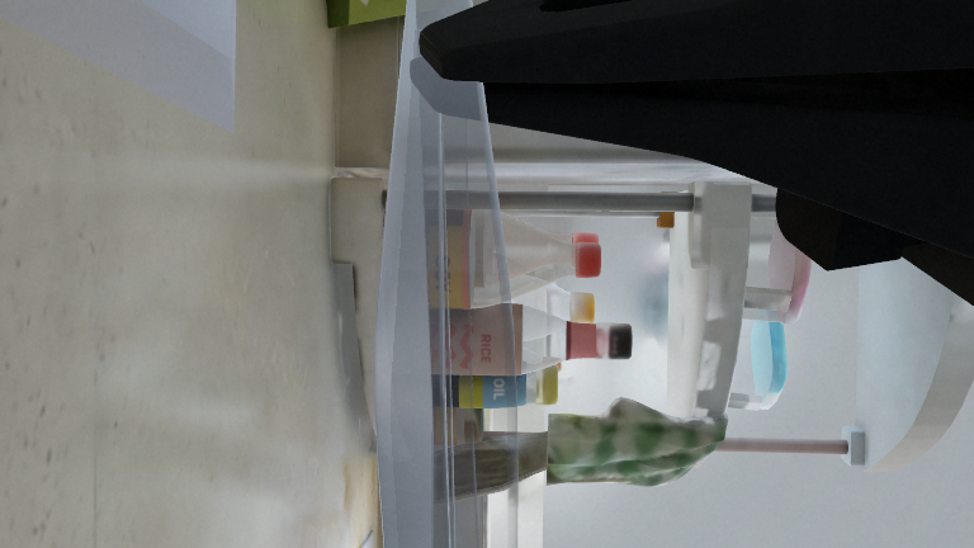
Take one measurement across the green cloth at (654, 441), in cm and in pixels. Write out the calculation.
Physical span ≈ 15.0 cm
Opposite edges: (548, 440), (717, 443)
Span in pixels = √((717 − 548)² + (443 − 440)²) = 169 px
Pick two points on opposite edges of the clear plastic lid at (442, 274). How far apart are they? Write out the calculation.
Physical span ≈ 1.0 cm
Opposite edges: (378, 275), (508, 273)
Span in pixels = √((508 − 378)² + (275 − 273)²) = 130 px
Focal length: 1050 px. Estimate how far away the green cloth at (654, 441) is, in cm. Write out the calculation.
Depth = focal length × physical span / span in pixels = 1050 × 15.0 / 169 = 93.2 cm
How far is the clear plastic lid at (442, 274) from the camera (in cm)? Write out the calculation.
Depth = focal length × physical span / span in pixels = 1050 × 1.0 / 130 = 8.1 cm
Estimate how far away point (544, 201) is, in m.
0.844
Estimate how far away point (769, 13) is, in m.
0.118
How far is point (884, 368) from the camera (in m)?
1.010
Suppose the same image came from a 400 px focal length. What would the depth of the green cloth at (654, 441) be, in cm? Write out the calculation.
Depth = focal length × physical span / span in pixels = 400 × 15.0 / 169 = 35.5 cm
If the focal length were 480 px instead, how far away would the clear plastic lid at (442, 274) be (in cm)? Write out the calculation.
Depth = focal length × physical span / span in pixels = 480 × 1.0 / 130 = 3.7 cm
